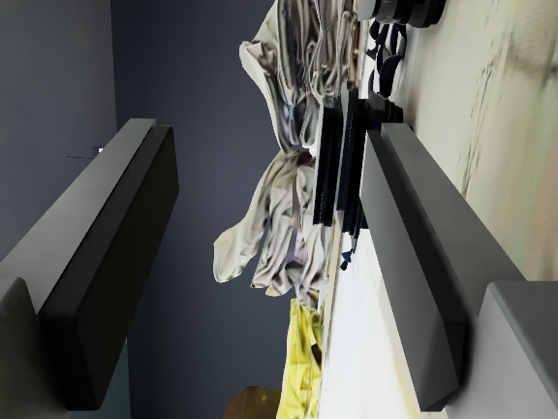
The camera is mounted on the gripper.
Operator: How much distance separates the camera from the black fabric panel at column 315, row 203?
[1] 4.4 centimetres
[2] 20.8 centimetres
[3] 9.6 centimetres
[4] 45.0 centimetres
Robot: [4] 45.0 centimetres
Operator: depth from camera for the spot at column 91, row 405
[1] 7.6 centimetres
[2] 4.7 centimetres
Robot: [2] 4.7 centimetres
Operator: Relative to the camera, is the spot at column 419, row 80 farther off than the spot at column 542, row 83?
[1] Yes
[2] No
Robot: [1] Yes
